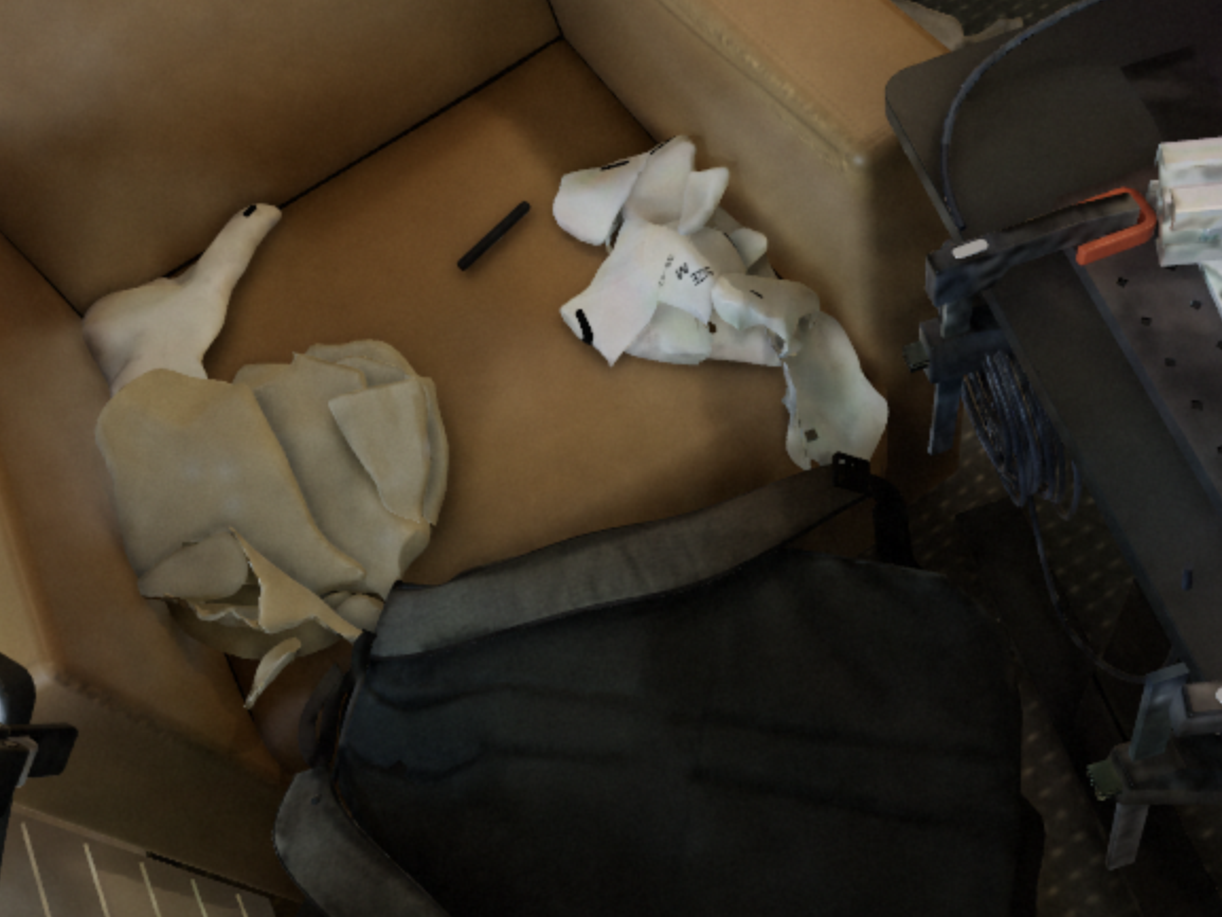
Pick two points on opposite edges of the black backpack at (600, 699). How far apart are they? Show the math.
True span ≈ 49.3 cm
Opposite edges: (309, 699), (1020, 699)
Apparent span = 1020 - 309 = 711 px
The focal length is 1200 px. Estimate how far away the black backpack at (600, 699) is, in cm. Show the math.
Depth = focal length × true span / apparent span = 1200 × 49.3 / 711 = 83.2 cm
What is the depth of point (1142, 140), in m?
0.653
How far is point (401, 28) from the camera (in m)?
1.114
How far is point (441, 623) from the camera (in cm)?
85.2
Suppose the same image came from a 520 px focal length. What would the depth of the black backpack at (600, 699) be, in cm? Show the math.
Depth = focal length × true span / apparent span = 520 × 49.3 / 711 = 36.1 cm
